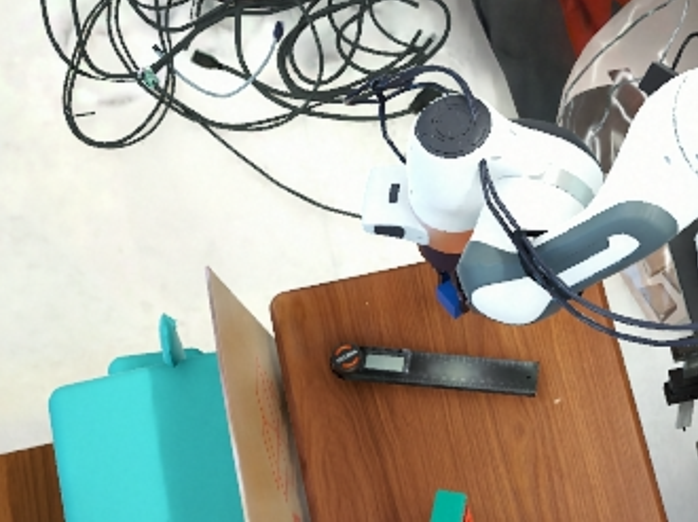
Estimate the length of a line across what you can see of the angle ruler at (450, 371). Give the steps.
Actual size ≈ 21.5 cm
Edge pixels: (330, 359), (537, 380)
Size in pixels = √((537 - 330)² + (380 - 359)²) = 208 px
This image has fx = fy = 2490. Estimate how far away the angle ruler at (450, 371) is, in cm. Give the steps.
Distance from the camera = focal length × actual size / size in pixels = 2490 × 21.5 / 208 = 257.4 cm
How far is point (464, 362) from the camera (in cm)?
259.1
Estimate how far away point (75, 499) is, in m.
2.524
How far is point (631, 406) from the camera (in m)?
2.582
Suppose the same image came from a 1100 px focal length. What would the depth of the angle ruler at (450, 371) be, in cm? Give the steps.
Distance from the camera = focal length × actual size / size in pixels = 1100 × 21.5 / 208 = 113.7 cm
